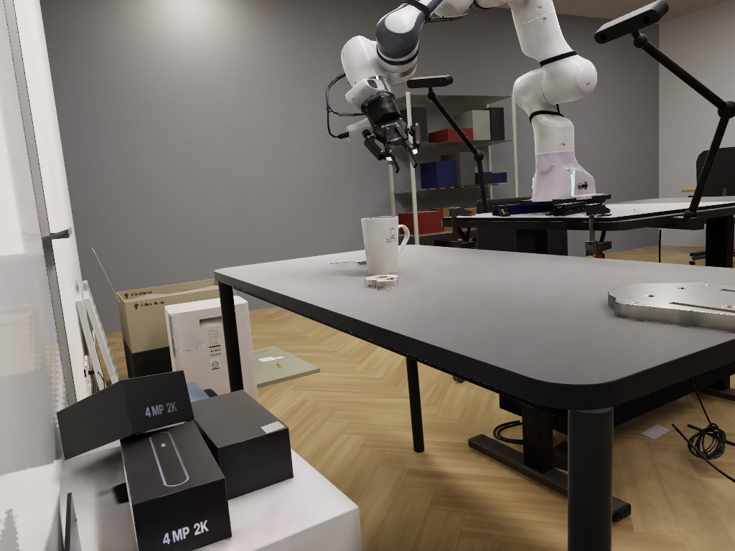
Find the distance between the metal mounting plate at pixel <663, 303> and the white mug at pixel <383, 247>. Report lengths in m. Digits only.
0.645

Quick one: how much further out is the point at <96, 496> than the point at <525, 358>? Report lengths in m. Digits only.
0.188

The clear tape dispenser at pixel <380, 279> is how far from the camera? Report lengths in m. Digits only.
1.083

